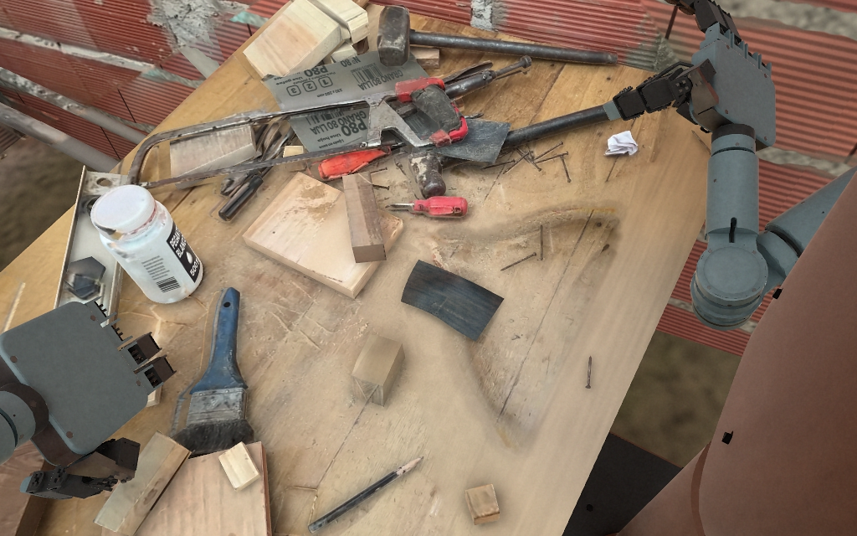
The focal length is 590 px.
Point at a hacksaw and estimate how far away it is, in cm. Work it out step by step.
Position in the image: (428, 94)
Endpoints: (135, 154), (458, 109)
Span in the image = √((458 − 135)² + (154 − 109)²) = 326 px
True span ≈ 45.1 cm
Distance = focal length × true span / span in the image = 590 × 45.1 / 326 = 81.6 cm
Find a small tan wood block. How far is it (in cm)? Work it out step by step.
Position in the image: (372, 381)
Endpoints: (363, 399), (389, 339)
Span in the image = √((389 − 363)² + (399 − 339)²) = 65 px
True span ≈ 6.9 cm
Distance = focal length × true span / span in the image = 590 × 6.9 / 65 = 62.6 cm
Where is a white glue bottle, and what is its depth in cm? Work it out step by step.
Position in the image: (166, 262)
Endpoints: (128, 274), (184, 238)
Span in the image = √((184 − 128)² + (274 − 238)²) = 67 px
True span ≈ 7.3 cm
Distance = focal length × true span / span in the image = 590 × 7.3 / 67 = 64.3 cm
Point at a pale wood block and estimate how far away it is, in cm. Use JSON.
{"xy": [163, 461], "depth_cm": 54.1}
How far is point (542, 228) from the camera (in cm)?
74.4
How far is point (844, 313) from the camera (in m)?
0.209
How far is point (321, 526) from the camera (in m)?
0.557
